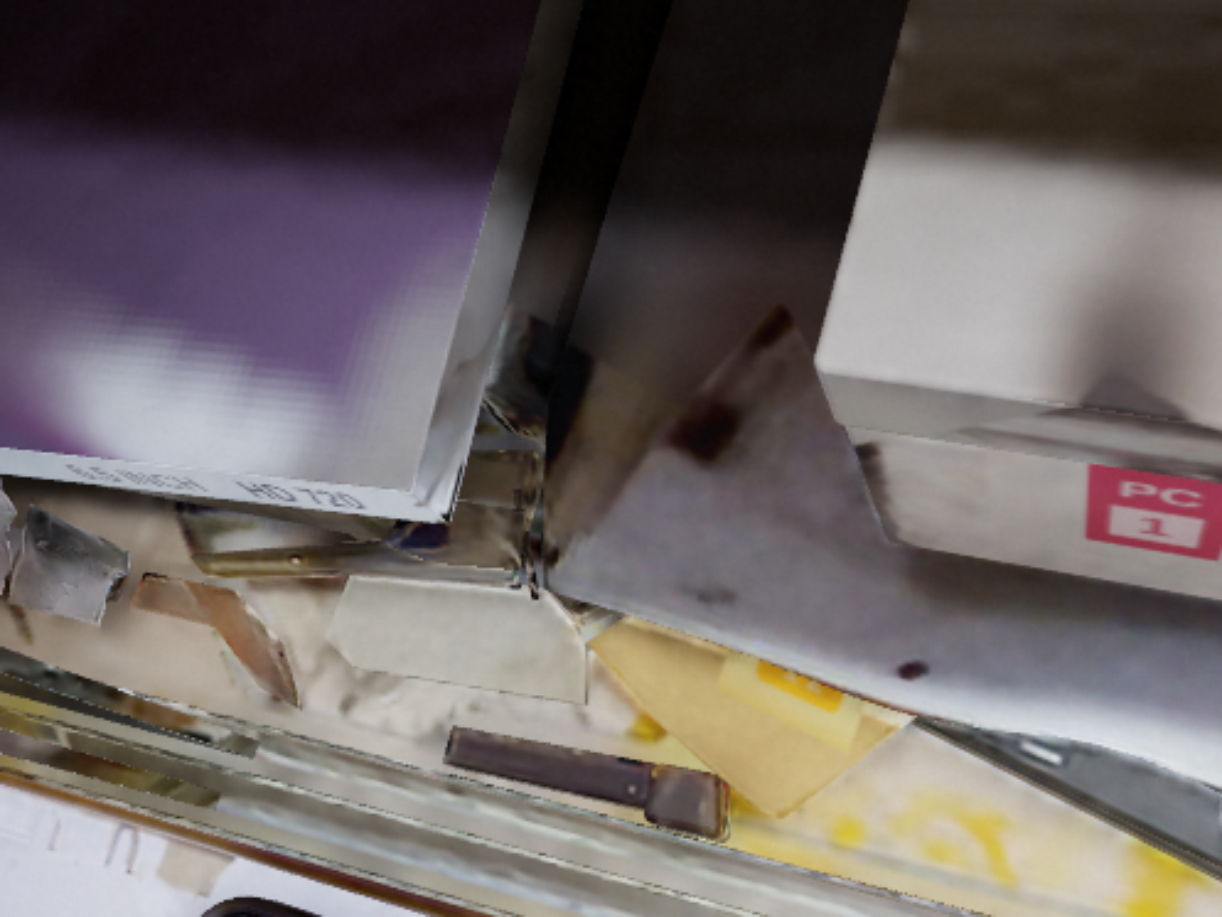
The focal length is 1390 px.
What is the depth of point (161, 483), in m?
0.232
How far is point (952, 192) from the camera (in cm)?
15.4
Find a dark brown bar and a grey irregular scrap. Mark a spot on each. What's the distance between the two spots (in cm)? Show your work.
Dark brown bar: pixel (559, 768), depth ≈ 24.5 cm
Grey irregular scrap: pixel (62, 574), depth ≈ 26.2 cm
Difference in the image plane ≈ 10.2 cm
Depth difference = 26.2 - 24.5 = 1.7 cm
Total distance = √(difference in the image plane² + depth difference²) = √(10.2² + 1.7²) = 10.3 cm
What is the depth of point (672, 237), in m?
0.231
